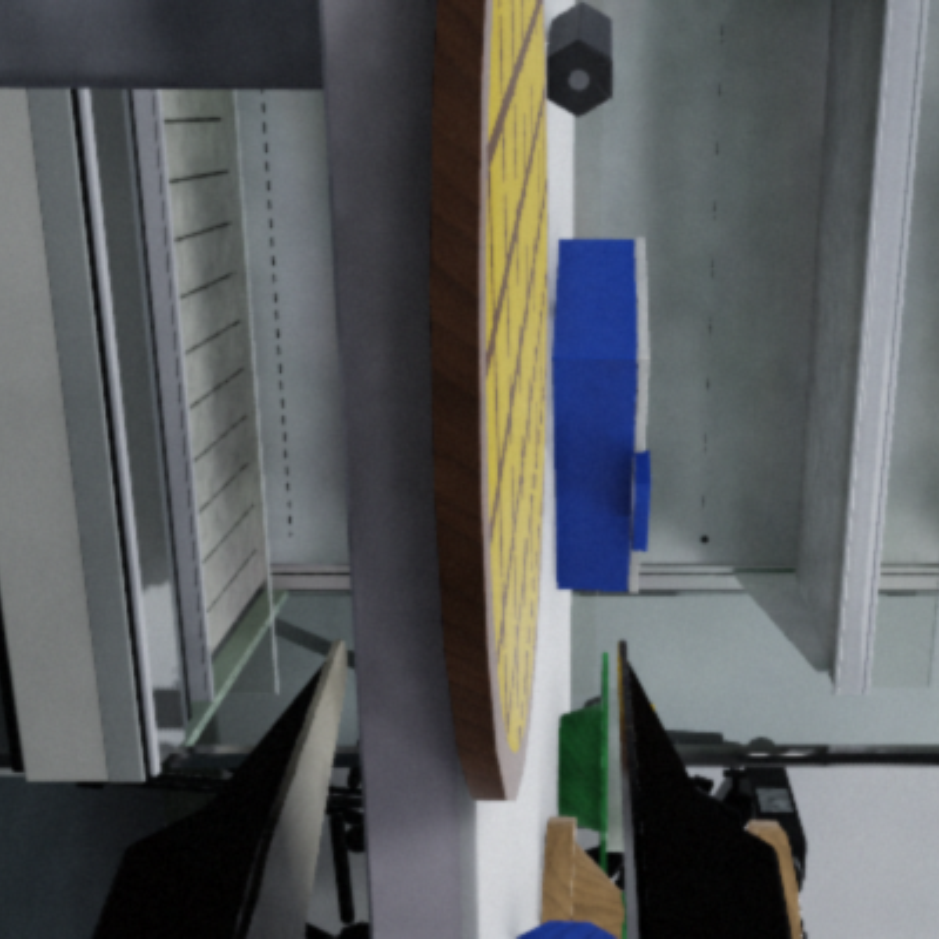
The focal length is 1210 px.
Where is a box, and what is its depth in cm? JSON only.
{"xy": [588, 522], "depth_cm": 47.9}
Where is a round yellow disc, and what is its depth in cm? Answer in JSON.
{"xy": [491, 684], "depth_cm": 14.2}
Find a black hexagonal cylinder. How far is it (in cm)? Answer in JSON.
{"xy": [590, 59], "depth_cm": 34.8}
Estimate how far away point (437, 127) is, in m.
0.121
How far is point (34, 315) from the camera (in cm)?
103.6
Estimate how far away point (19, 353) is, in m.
1.045
